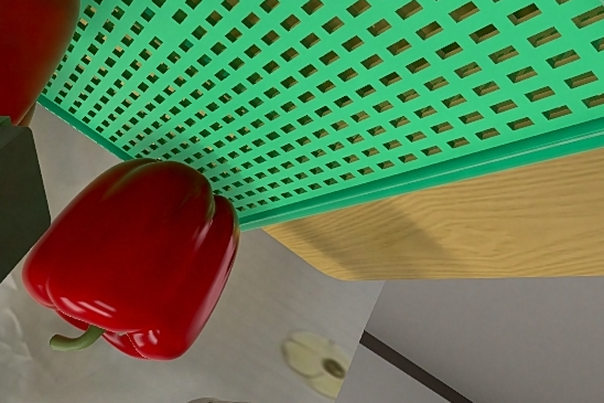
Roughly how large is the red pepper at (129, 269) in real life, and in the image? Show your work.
Physical size: about 8.6 cm
Edges: (76, 351), (196, 170)
Size in pixels = sqrt((196 - 76)^2 + (351 - 170)^2) = 217 px
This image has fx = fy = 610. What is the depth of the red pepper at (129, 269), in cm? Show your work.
Distance = focal length * physical size / size in pixels = 610 * 8.6 / 217 = 24.2 cm
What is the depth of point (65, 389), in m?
0.493
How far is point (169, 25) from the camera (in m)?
0.190
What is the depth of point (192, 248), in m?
0.245
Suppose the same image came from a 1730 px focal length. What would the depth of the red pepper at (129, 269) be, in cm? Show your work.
Distance = focal length * physical size / size in pixels = 1730 * 8.6 / 217 = 68.6 cm
